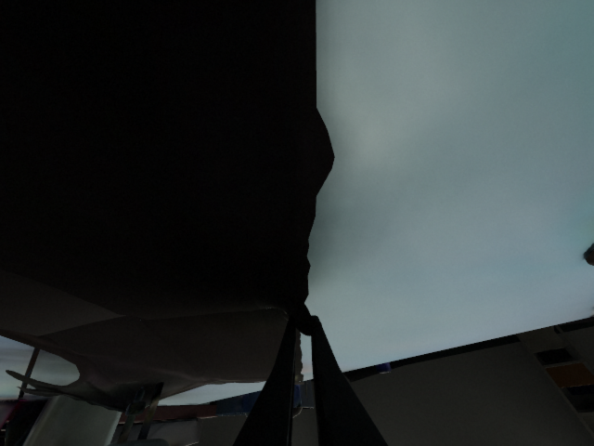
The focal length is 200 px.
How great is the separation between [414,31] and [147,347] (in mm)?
232

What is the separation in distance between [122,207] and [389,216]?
10.0cm

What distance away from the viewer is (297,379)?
233 millimetres

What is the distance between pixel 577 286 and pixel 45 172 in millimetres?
320

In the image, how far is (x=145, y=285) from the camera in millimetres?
94

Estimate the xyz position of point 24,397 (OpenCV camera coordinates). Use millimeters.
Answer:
(-479, 306, 354)

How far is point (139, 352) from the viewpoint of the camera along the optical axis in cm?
16.0

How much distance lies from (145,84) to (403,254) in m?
0.124

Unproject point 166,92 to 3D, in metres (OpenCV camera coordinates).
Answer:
(-0.029, -0.029, 0.044)

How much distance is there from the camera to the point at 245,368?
0.214 meters

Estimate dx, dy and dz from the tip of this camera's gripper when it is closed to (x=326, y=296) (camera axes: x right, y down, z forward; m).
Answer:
(0.017, -0.003, 0.029)

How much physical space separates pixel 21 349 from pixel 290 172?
11.96 inches

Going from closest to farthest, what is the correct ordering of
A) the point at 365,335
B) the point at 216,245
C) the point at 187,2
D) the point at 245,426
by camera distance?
1. the point at 187,2
2. the point at 245,426
3. the point at 216,245
4. the point at 365,335

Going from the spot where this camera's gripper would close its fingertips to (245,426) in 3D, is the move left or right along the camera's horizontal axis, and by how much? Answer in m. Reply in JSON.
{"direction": "left", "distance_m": 0.019}

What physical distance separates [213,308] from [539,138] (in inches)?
6.34

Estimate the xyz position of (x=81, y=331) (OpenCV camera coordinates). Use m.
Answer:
(-0.134, 0.067, 0.126)

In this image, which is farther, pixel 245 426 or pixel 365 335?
pixel 365 335

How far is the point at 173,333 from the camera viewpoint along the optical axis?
14.1 centimetres

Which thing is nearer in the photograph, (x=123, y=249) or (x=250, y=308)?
(x=123, y=249)

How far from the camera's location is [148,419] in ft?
0.617

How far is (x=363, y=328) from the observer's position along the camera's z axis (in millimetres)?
204

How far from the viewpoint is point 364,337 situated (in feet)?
0.753

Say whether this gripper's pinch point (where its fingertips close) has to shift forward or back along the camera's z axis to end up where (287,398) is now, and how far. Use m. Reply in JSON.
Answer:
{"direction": "back", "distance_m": 0.048}

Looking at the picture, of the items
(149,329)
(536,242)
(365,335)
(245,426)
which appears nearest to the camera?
(245,426)

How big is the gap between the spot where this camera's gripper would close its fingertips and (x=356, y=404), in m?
0.053

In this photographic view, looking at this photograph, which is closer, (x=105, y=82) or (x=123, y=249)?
(x=105, y=82)

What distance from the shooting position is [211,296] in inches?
4.33
